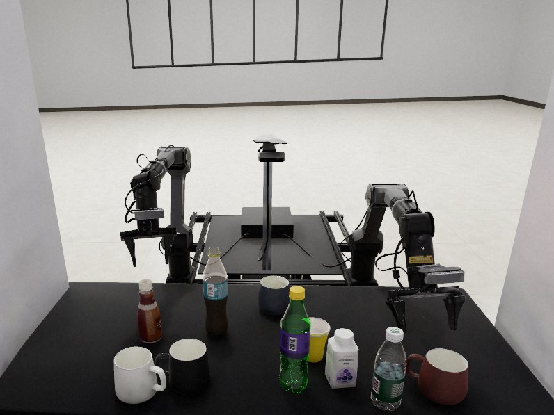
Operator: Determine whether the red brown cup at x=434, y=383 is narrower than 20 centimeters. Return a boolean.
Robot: True
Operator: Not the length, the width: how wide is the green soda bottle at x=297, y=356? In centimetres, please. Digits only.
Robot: 6.1
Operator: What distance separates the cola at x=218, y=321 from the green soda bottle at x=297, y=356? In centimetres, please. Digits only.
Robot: 28.4
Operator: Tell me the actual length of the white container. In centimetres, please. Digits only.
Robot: 13.2
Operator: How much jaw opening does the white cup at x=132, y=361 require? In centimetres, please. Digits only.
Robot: 10.9
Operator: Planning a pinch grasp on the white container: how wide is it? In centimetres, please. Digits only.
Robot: 6.9
